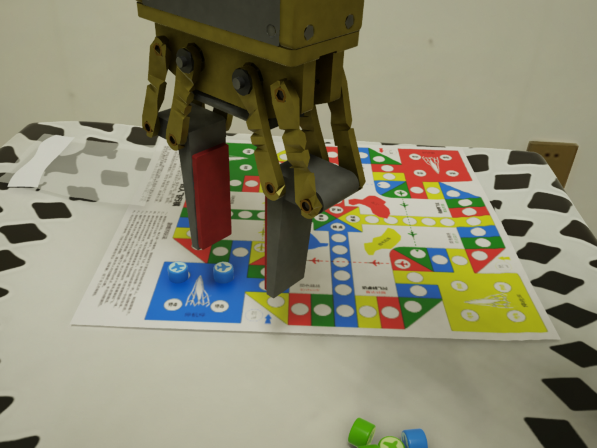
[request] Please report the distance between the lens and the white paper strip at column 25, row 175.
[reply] 17.1 inches.
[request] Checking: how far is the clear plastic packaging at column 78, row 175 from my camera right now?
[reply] 17.4 inches.
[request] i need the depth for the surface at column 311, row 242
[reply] 15.2 inches.
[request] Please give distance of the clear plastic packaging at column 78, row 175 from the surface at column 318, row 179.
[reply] 11.0 inches.
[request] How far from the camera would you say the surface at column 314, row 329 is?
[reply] 12.4 inches.
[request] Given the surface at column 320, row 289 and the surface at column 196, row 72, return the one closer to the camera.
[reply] The surface at column 196, row 72.
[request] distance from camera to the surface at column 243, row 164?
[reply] 18.7 inches.
